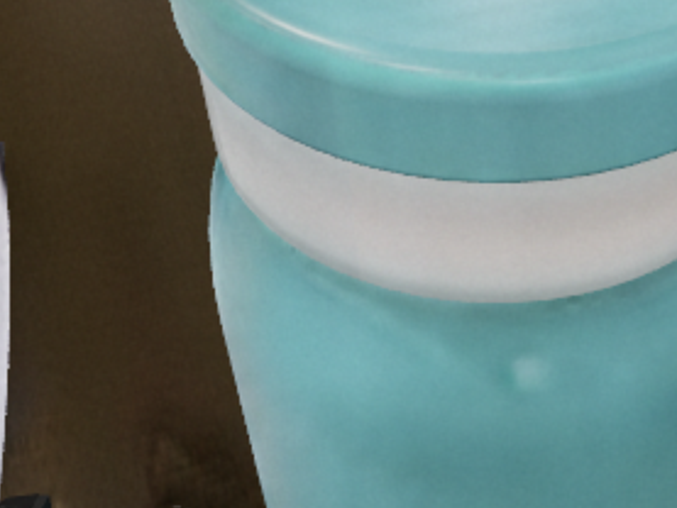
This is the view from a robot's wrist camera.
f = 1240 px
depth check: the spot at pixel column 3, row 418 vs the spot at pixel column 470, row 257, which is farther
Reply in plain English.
The more distant is the spot at pixel column 3, row 418.

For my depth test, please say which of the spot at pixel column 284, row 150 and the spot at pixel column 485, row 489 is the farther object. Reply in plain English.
the spot at pixel column 485, row 489

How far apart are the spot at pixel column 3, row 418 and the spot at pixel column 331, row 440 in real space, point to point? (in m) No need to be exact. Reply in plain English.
Roughly 0.19 meters.

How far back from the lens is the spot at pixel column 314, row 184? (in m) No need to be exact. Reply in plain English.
0.11 meters, roughly.

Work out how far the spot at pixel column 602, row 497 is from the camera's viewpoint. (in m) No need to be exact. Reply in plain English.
Estimated at 0.14 meters.

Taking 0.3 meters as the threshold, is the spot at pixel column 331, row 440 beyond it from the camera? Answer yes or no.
no

